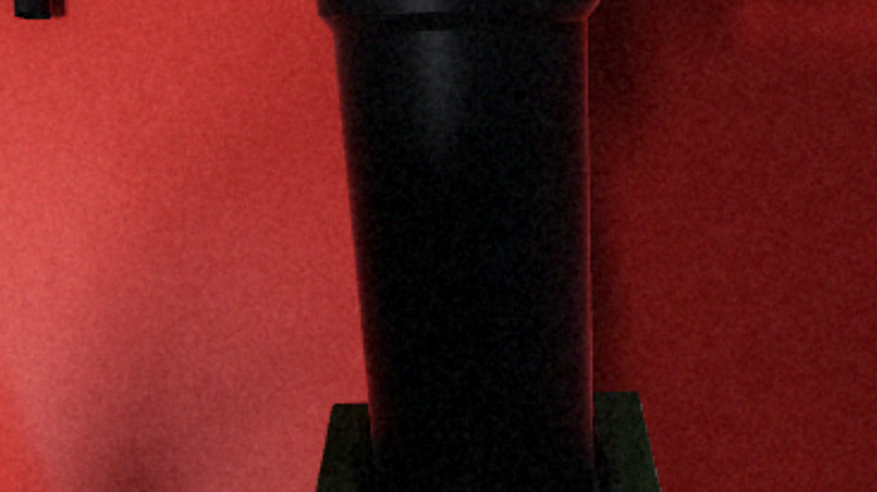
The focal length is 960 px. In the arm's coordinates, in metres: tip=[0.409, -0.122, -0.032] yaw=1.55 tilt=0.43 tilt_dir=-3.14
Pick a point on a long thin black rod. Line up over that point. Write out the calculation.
Long thin black rod: pixel (32, 5)
Going straight down, the gripper lands at: (489, 397)
Gap right in the image: about -0.091 m
Gap up in the image: about 0.089 m
Image right, in the arm's axes = (cos(yaw), sin(yaw)) = (cos(1.55), sin(1.55)) = (0.021, 1.000)
Image up, in the arm's axes = (-sin(yaw), cos(yaw)) = (-1.000, 0.021)
Move = gap right * image right + gap up * image up = -0.091 * (0.021, 1.000) + 0.089 * (-1.000, 0.021) = (-0.091, -0.089) m
New position = tip + move = (0.409, -0.122) + (-0.091, -0.089) = (0.318, -0.211) m
Length of the move = sqrt((-0.091)^2 + (-0.089)^2) = 0.127 m
Lined up before the move (within 0.02 m)? 0.127 >= 0.02, so no
